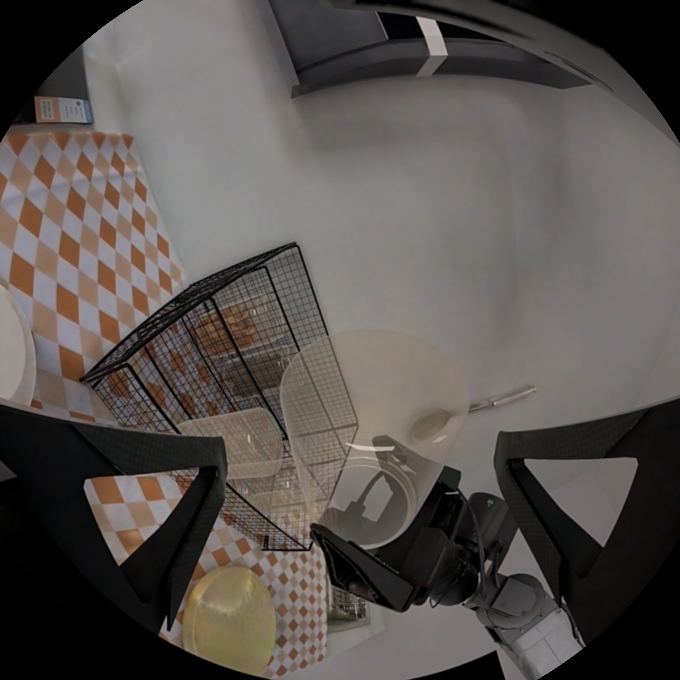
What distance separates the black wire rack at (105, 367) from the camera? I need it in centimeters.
about 17.3 cm
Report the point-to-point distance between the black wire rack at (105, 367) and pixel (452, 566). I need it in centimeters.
about 34.1 cm
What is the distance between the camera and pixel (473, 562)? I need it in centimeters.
about 19.9 cm
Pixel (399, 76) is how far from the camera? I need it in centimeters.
about 26.8 cm
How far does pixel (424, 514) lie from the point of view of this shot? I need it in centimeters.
about 18.5 cm
